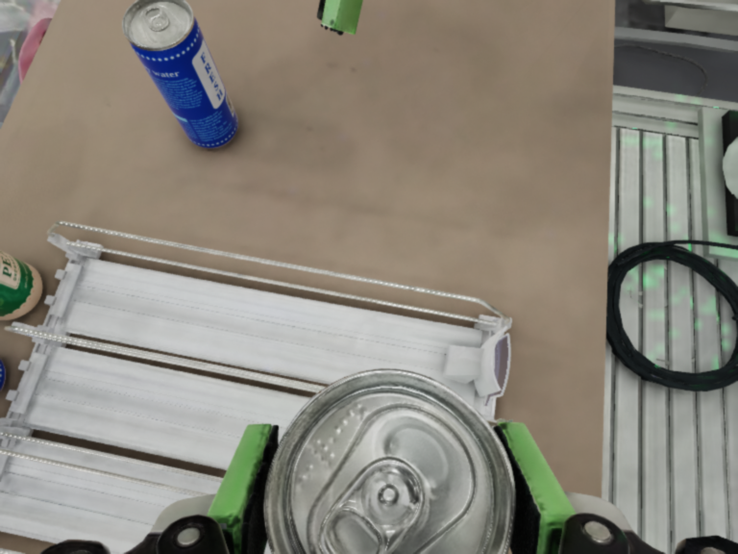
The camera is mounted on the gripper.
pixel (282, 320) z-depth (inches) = 16
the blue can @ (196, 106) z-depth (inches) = 16
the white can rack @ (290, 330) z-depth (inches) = 16
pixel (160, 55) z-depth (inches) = 14
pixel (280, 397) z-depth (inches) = 15
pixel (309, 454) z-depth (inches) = 4
